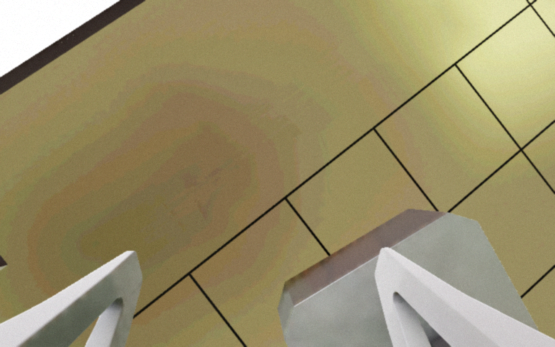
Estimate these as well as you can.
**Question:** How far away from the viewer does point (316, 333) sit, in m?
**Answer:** 0.758 m

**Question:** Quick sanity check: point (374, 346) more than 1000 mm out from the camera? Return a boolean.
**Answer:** False

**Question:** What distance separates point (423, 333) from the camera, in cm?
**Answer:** 9.1 cm

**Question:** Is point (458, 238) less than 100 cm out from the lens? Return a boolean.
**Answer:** True

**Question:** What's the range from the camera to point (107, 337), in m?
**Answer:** 0.087 m

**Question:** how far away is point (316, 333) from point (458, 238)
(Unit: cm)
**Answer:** 45.5 cm

